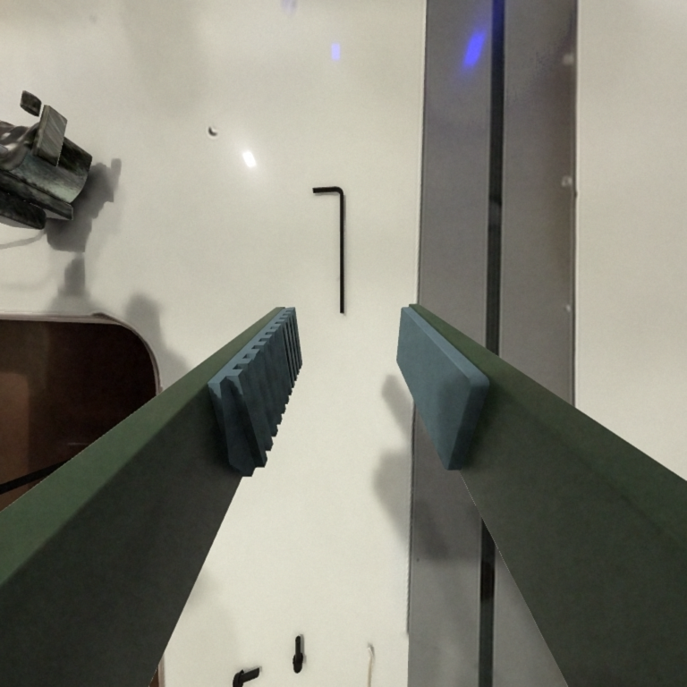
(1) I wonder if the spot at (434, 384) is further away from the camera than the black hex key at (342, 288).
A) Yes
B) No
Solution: B
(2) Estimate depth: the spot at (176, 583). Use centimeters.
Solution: 2.6 cm
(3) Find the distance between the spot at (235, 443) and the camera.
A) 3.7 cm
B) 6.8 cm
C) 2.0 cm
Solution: A
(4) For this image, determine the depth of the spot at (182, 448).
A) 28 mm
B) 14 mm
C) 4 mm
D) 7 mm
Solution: A
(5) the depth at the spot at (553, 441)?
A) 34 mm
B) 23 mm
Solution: B
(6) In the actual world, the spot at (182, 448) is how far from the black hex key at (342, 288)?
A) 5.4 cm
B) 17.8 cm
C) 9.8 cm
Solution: B
